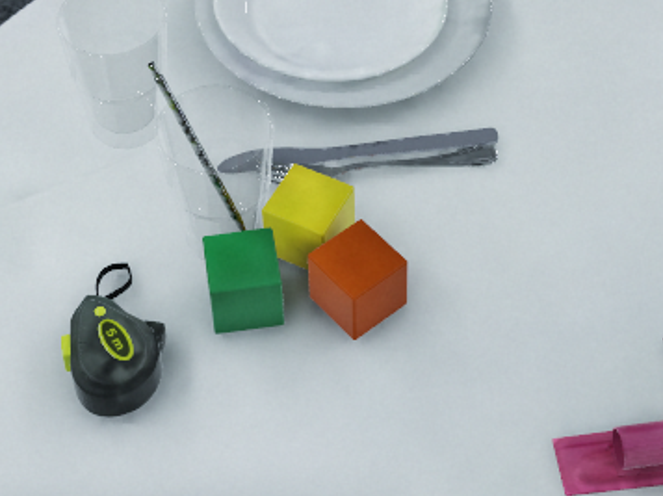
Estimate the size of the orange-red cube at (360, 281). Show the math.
Physical size ≈ 6.7 cm
Opposite edges: (330, 239), (386, 317)
Size in pixels = √((386 − 330)² + (317 − 239)²) = 96 px
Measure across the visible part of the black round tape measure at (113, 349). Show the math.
Physical size ≈ 8.3 cm
Opposite edges: (83, 299), (146, 402)
Size in pixels = √((146 − 83)² + (402 − 299)²) = 121 px
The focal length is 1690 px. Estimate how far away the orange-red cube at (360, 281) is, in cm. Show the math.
Depth = focal length × physical size / size in pixels = 1690 × 6.7 / 96 = 117.9 cm
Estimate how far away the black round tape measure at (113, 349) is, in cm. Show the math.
Depth = focal length × physical size / size in pixels = 1690 × 8.3 / 121 = 115.9 cm
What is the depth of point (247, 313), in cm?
116.0
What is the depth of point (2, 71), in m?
1.371
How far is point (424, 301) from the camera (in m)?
1.184
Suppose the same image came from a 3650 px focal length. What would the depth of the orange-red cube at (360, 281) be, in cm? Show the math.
Depth = focal length × physical size / size in pixels = 3650 × 6.7 / 96 = 254.7 cm
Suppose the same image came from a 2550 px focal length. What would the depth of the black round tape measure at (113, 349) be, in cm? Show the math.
Depth = focal length × physical size / size in pixels = 2550 × 8.3 / 121 = 174.9 cm
